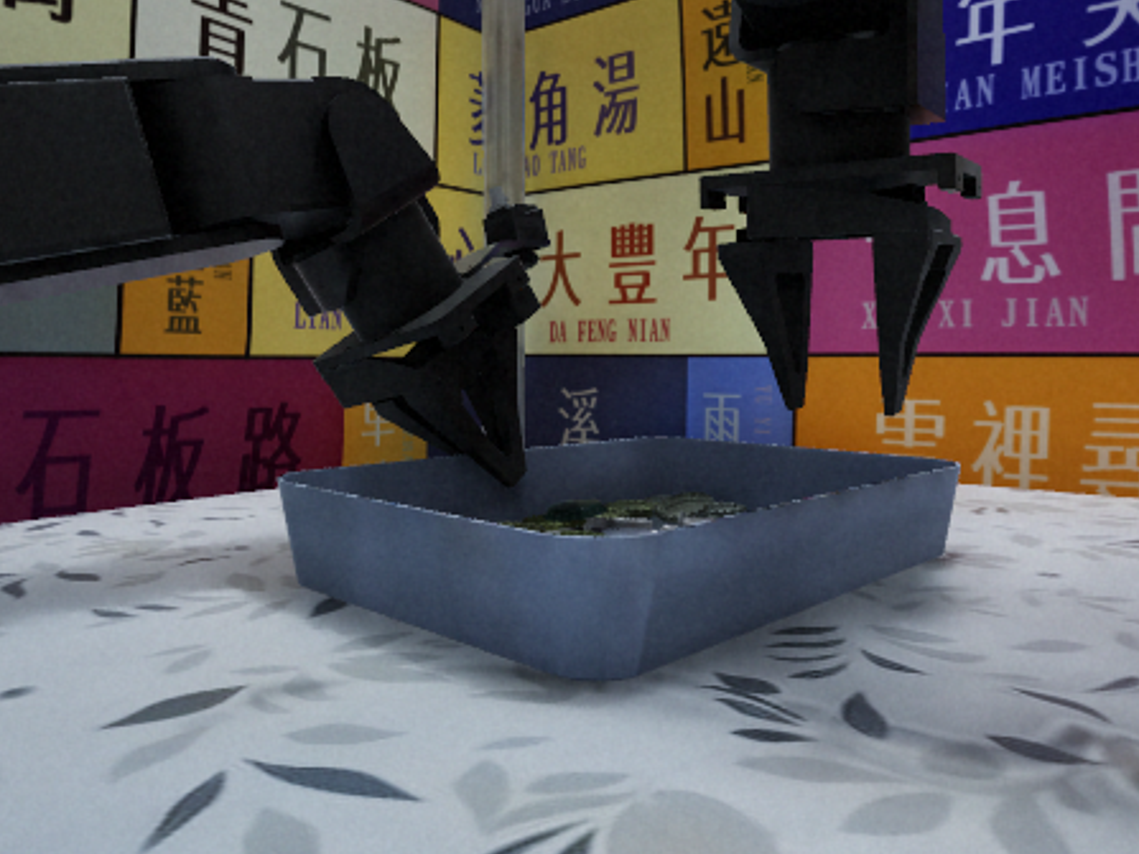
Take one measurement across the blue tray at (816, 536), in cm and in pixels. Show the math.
Actual size ≈ 26.8 cm
Edge pixels: (311, 590), (949, 527)
Apparent size = √((949 − 311)² + (590 − 527)²) = 641 px
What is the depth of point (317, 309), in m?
0.426
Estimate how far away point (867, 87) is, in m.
0.346
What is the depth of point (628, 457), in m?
0.522
